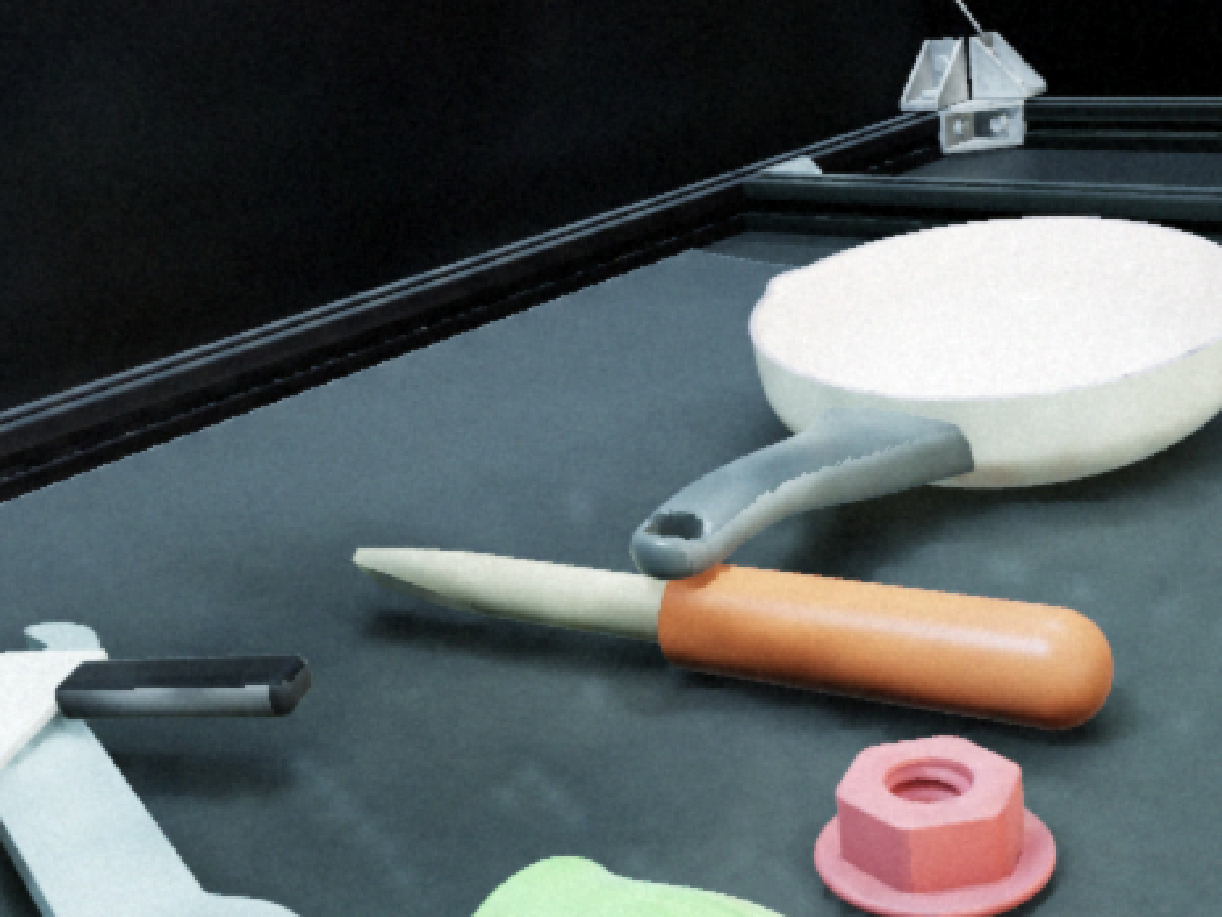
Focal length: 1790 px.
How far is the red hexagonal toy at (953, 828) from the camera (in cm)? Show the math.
Physical span ≈ 3.3 cm
Endpoints: (816, 848), (1037, 817)
Apparent span = √((1037 − 816)² + (848 − 817)²) = 223 px
Distance from the camera = focal length × physical span / apparent span = 1790 × 3.3 / 223 = 26.5 cm
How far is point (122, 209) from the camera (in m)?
0.525
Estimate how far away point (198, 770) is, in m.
0.317
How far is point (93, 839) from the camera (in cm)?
28.1
